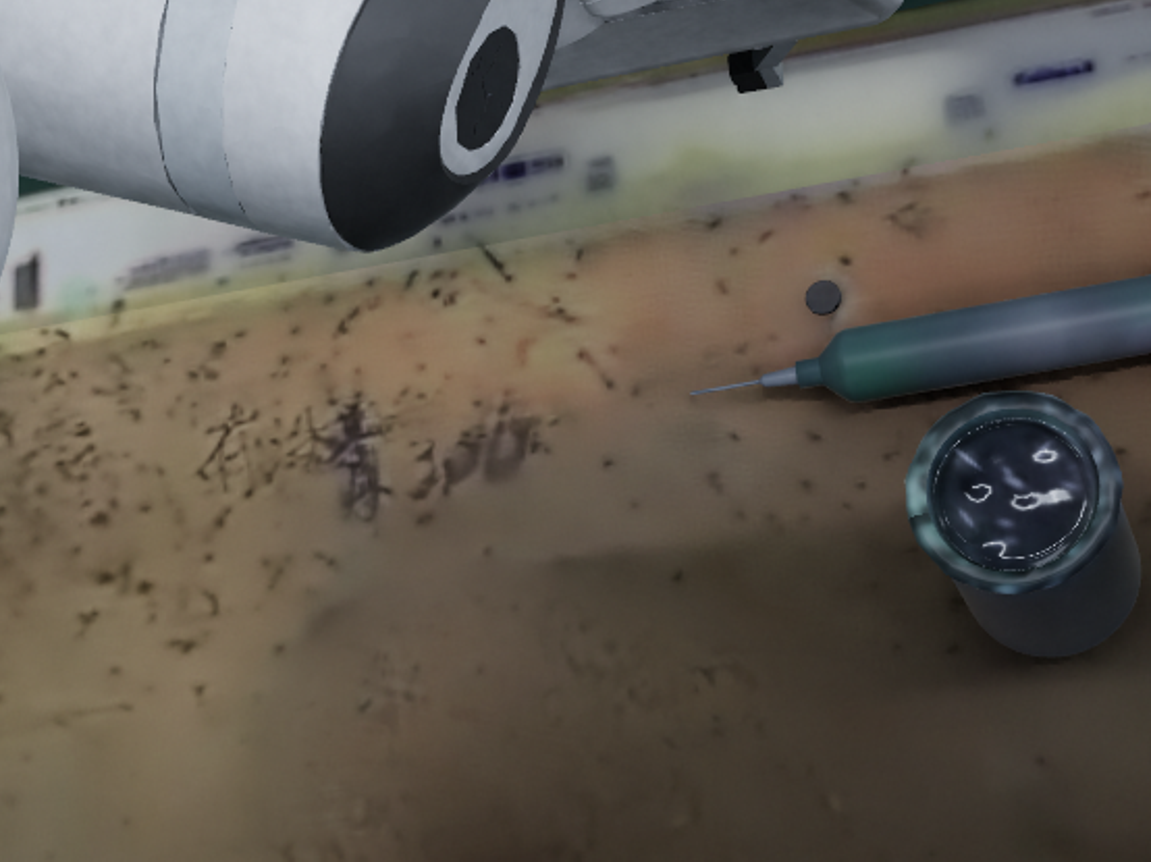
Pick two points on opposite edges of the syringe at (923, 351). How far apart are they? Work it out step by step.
Actual span ~ 2.6 cm
Opposite edges: (917, 315), (930, 390)
Span in pixels = sqrt((930 - 917)**2 + (390 - 315)**2) = 76 px
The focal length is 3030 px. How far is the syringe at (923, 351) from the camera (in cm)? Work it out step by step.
Depth = focal length * actual span / span in pixels = 3030 * 2.6 / 76 = 103.7 cm
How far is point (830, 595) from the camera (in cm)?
104.8
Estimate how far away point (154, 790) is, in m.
1.105
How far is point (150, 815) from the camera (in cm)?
110.2
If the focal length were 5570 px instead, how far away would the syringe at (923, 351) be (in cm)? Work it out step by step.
Depth = focal length * actual span / span in pixels = 5570 * 2.6 / 76 = 190.6 cm
